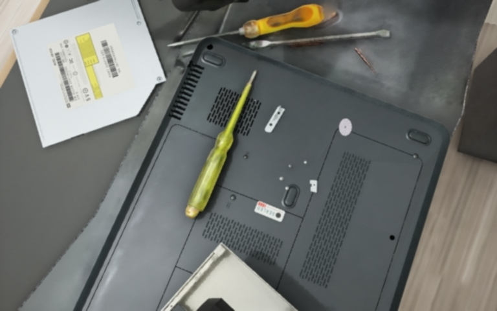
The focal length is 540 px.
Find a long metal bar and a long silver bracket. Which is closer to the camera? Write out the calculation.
Long metal bar: at (257, 43), depth ~ 54.1 cm
Long silver bracket: at (275, 119), depth ~ 48.3 cm
Comparison: 48.3 < 54.1
Closer: long silver bracket
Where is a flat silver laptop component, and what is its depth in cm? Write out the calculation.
Position in the image: (65, 59)
Edge pixels: (25, 88), (154, 47)
Span in pixels = sqrt((154 - 25)**2 + (88 - 47)**2) = 135 px
Real span ~ 13.0 cm
Depth = focal length * real span / span in pixels = 540 * 13.0 / 135 = 52.0 cm
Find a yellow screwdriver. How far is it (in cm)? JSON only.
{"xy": [313, 15], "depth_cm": 53.4}
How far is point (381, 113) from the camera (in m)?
0.490
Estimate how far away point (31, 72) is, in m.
0.530
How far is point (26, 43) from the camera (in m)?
0.538
